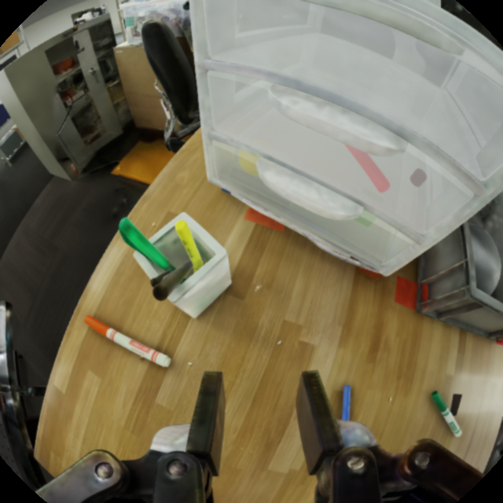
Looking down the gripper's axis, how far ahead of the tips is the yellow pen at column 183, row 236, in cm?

It's 9.0 cm.

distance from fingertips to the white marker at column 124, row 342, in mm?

Around 228 mm to the white marker at column 124, row 342.

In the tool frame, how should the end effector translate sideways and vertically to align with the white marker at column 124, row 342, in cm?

It's 16.1 cm left and 9.2 cm down.

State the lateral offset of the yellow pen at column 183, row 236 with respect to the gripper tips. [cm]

Maybe 5.3 cm left.

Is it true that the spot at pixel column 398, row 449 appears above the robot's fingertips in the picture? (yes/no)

No.

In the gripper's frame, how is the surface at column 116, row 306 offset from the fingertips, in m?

Move 0.189 m left, 0.065 m down and 0.172 m forward.

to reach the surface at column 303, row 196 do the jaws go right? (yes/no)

Yes.

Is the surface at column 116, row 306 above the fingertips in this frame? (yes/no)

Yes.

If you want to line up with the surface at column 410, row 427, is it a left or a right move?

Confirmed: right.

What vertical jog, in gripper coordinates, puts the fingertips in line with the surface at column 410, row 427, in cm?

It's 22.9 cm down in the gripper's frame.

